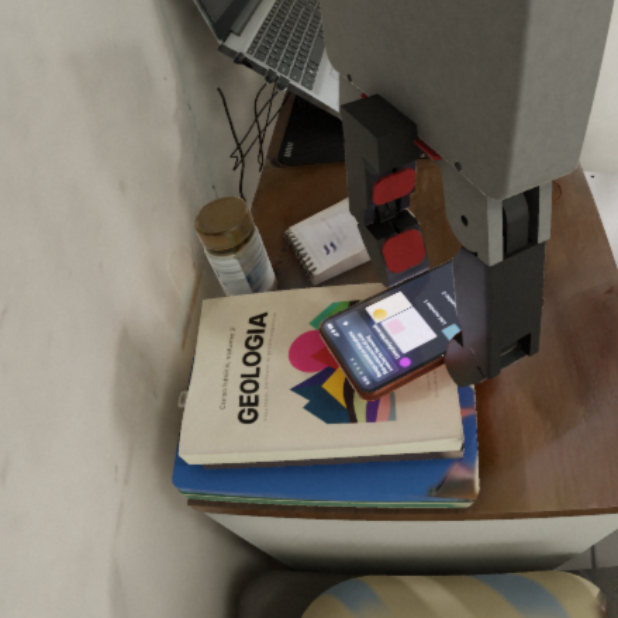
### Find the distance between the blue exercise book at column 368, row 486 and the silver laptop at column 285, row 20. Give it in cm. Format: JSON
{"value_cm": 69.3}

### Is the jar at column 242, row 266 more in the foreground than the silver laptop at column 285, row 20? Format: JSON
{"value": true}

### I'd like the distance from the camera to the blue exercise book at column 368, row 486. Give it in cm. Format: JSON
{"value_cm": 40.4}

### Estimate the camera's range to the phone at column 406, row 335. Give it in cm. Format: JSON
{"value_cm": 38.4}

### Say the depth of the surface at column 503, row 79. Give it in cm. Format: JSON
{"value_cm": 16.9}

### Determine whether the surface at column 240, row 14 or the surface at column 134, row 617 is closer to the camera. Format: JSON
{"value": "surface at column 134, row 617"}

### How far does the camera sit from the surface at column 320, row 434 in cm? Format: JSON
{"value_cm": 39.7}

